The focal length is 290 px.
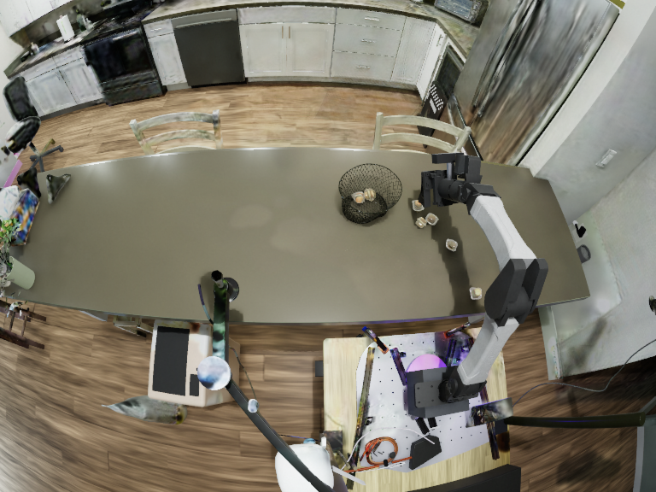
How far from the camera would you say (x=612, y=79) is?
56.6 centimetres

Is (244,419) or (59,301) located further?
(244,419)

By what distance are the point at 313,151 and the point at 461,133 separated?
2.263 ft

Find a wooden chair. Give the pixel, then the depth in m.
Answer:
[175, 116], 1.106 m

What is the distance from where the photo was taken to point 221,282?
45.5 cm

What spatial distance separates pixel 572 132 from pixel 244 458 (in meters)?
2.227

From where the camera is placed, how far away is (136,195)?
0.917 meters

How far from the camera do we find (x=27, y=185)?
804 millimetres

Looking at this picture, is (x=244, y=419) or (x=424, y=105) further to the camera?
(x=424, y=105)

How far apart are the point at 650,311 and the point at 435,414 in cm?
138.5

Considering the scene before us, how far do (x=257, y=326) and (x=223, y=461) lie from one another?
0.841m

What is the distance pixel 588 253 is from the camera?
4.215 feet

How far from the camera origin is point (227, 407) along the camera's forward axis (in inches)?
55.58

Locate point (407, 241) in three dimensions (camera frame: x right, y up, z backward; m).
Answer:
(0.249, 0.015, -0.907)

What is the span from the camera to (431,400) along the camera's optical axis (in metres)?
0.690

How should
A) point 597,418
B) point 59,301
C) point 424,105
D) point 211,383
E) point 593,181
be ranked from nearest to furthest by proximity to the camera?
point 211,383 → point 597,418 → point 59,301 → point 593,181 → point 424,105

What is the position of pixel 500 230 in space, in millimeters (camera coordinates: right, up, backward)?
(330, 30, -498)

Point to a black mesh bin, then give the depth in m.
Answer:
(382, 214), 0.921 m

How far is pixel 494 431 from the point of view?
770 mm
